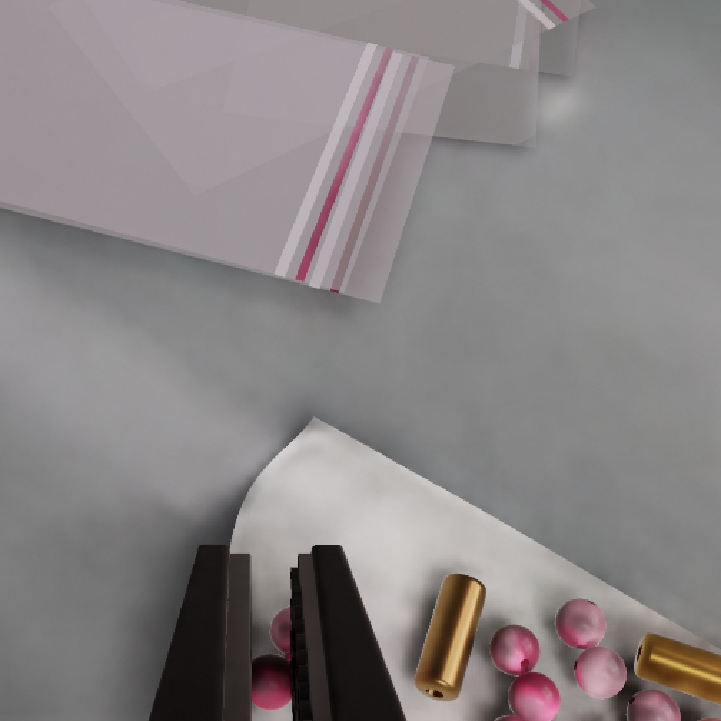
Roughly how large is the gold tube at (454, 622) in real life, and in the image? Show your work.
Actual size ≈ 2.0 cm
Edges: (433, 699), (467, 575)
Size in the image = √((467 - 433)² + (699 - 575)²) = 129 px
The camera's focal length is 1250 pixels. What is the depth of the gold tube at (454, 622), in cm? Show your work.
Depth = focal length · actual size / size in the image = 1250 · 2.0 / 129 = 19.4 cm
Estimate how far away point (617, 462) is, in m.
0.224
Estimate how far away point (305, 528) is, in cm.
21.4
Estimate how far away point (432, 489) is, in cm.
21.9
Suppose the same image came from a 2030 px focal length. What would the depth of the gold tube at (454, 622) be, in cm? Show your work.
Depth = focal length · actual size / size in the image = 2030 · 2.0 / 129 = 31.5 cm
